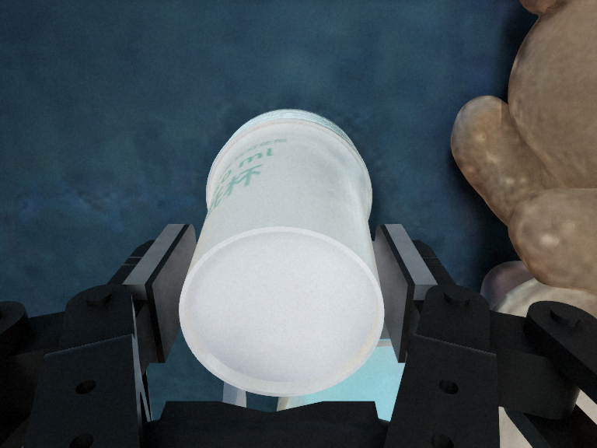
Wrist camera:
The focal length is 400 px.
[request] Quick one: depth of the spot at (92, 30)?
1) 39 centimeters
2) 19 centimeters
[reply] 2
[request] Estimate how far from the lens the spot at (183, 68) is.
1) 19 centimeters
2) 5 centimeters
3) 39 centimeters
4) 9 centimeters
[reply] 1
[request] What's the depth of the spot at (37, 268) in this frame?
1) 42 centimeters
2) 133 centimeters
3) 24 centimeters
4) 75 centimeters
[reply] 3
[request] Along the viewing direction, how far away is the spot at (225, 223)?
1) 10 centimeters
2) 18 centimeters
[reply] 1
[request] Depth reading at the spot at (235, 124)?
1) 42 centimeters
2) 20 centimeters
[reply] 2
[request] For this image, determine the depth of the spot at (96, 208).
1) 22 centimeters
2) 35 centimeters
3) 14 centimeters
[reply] 1
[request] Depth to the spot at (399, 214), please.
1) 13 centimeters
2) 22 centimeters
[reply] 2
